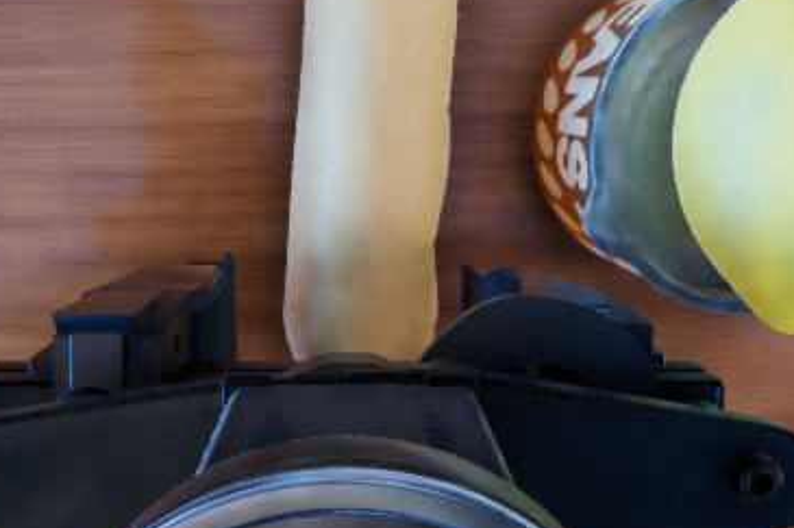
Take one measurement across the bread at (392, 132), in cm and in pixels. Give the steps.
Real size ≈ 2.9 cm
Endpoints: (296, 125), (450, 137)
Size in pixels = √((450 - 296)² + (137 - 125)²) = 154 px
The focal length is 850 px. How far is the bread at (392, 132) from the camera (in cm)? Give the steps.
Distance = focal length × real size / size in pixels = 850 × 2.9 / 154 = 16.0 cm
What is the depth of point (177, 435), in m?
0.093
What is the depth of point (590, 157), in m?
0.155
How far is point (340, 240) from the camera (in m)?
0.151
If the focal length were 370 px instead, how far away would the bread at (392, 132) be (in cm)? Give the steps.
Distance = focal length × real size / size in pixels = 370 × 2.9 / 154 = 7.0 cm
